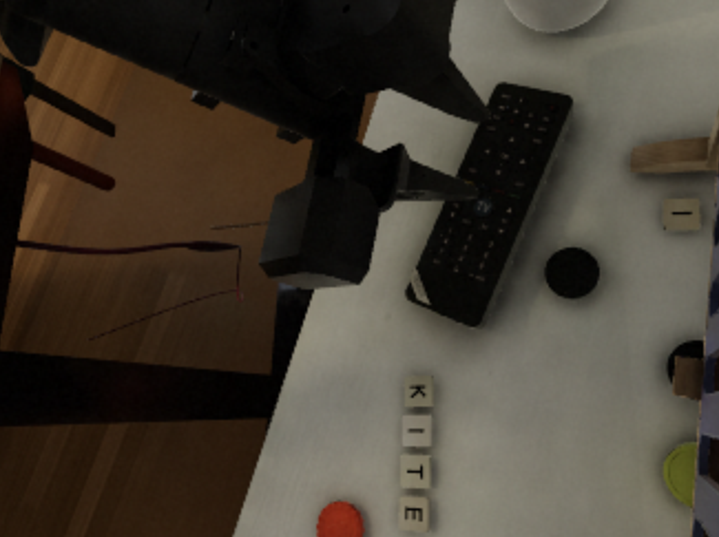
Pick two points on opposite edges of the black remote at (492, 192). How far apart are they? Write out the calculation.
Actual size ≈ 16.2 cm
Edges: (441, 315), (537, 88)
Size in the image = √((537 - 441)² + (315 - 88)²) = 246 px
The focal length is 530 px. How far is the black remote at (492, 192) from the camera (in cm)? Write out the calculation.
Depth = focal length · actual size / size in the image = 530 · 16.2 / 246 = 34.9 cm
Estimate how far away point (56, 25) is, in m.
0.189
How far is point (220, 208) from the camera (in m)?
1.290
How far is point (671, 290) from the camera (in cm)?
31.4
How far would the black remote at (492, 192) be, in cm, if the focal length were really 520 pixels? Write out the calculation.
Depth = focal length · actual size / size in the image = 520 · 16.2 / 246 = 34.2 cm
